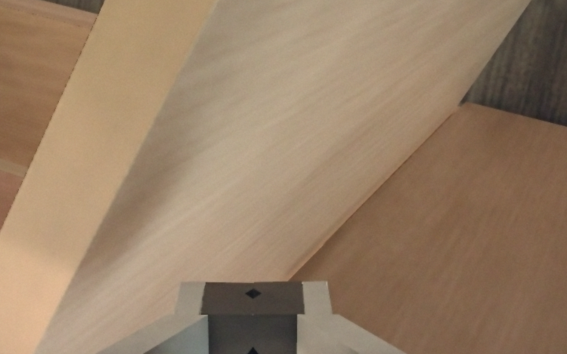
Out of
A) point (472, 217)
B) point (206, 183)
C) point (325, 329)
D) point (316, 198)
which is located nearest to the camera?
point (325, 329)

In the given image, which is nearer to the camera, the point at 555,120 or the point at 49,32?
the point at 555,120

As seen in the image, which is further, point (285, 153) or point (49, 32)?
point (49, 32)

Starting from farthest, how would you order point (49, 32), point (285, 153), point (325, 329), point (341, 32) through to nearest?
point (49, 32) → point (285, 153) → point (341, 32) → point (325, 329)

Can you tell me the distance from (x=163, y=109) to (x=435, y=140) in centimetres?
68.4

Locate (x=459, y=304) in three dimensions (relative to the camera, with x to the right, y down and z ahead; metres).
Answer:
(0.101, 0.074, 0.533)

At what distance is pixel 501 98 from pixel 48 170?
34.90 inches

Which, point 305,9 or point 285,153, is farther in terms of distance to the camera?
point 285,153

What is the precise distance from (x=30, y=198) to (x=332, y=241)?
1.383 feet

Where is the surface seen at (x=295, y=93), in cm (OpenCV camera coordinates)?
(0.3, -2.2, 24.4)

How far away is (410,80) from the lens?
1.485 feet

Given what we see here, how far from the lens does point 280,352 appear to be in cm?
16.9

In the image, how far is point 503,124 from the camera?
907 mm

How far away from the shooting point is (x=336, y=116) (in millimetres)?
326

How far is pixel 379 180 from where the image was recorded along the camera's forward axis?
0.69 metres

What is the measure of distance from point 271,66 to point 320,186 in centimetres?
21.2

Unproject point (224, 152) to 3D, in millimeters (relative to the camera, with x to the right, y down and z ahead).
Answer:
(-14, -6, 217)

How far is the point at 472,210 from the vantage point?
0.68 meters

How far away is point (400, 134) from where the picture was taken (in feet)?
1.97

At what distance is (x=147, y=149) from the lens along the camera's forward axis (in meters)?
0.17

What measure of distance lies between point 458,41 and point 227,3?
1.324 ft

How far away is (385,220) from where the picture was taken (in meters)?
0.63
